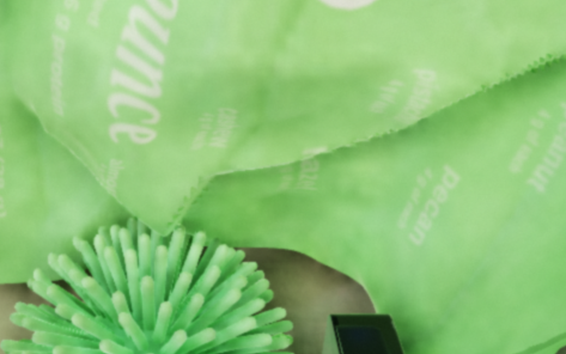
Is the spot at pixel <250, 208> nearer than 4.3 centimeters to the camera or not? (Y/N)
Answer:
N.
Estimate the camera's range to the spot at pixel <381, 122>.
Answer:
8.4 centimeters.
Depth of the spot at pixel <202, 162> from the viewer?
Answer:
8.2 centimeters.
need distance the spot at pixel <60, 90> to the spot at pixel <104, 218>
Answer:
2.6 centimeters.
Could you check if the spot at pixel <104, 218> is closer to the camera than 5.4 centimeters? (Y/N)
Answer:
N.
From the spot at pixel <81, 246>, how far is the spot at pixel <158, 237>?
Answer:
1.0 centimeters.
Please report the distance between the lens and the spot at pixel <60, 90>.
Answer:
7.8 centimeters.
